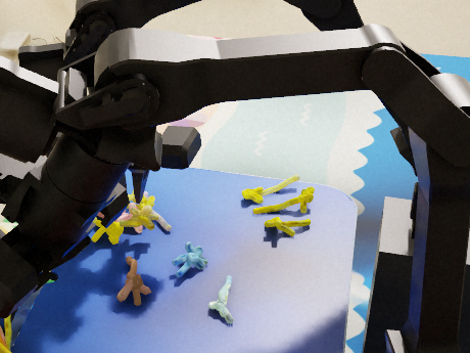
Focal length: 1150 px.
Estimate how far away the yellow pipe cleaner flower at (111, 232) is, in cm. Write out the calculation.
True size: about 3.0 cm
Opposite edges: (97, 231), (121, 233)
Apparent size = sqrt((121 - 97)^2 + (233 - 231)^2) = 24 px
Depth = focal length * true size / apparent size = 1150 * 3.0 / 24 = 143.8 cm
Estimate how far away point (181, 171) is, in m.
1.584
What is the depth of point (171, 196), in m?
1.522
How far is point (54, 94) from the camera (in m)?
0.850
